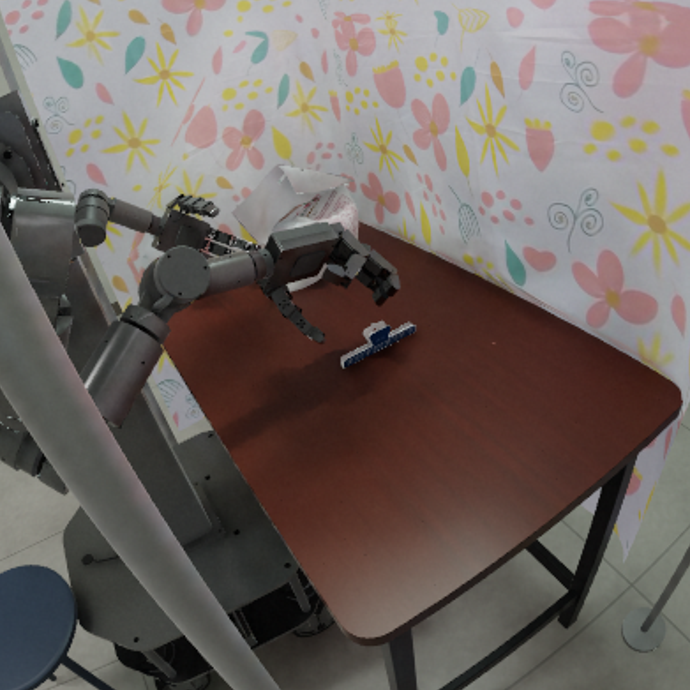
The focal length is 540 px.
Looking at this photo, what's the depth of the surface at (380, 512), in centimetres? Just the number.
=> 64.4
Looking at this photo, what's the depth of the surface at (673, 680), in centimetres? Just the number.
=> 94.5
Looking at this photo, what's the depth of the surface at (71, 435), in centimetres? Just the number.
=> 13.8
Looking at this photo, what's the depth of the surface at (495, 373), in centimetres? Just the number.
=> 82.2
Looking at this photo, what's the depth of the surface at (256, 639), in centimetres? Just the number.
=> 100.5
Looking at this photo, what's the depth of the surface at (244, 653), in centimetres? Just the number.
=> 23.3
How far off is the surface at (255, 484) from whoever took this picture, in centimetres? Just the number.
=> 71.5
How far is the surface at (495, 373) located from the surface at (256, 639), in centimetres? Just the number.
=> 72.6
